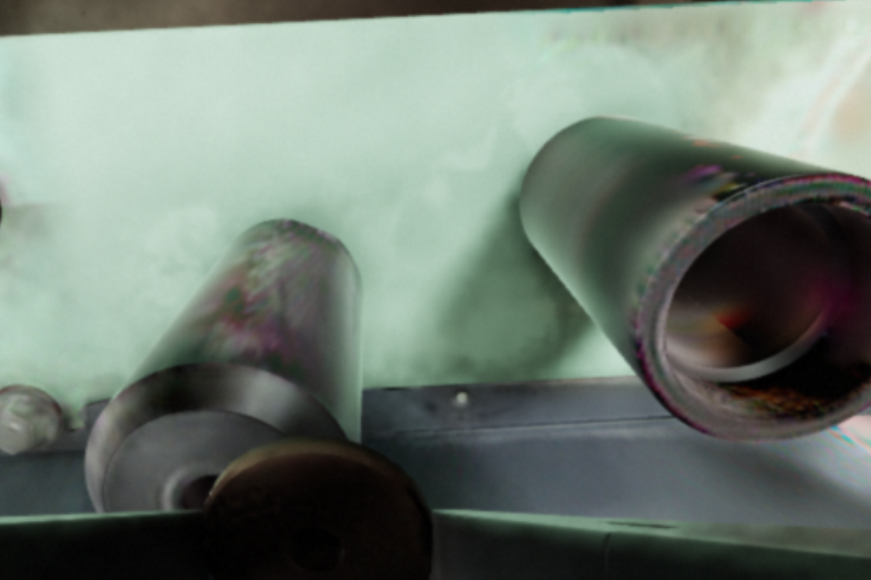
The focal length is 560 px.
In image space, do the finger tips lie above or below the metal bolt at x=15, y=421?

below

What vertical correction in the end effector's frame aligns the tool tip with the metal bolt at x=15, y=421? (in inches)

0.5 down

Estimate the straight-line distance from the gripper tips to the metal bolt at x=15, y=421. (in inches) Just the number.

6.9

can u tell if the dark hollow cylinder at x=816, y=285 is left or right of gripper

right

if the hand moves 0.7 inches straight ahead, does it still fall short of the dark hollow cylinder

yep

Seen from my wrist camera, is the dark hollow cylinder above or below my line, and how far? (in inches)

1.4 up

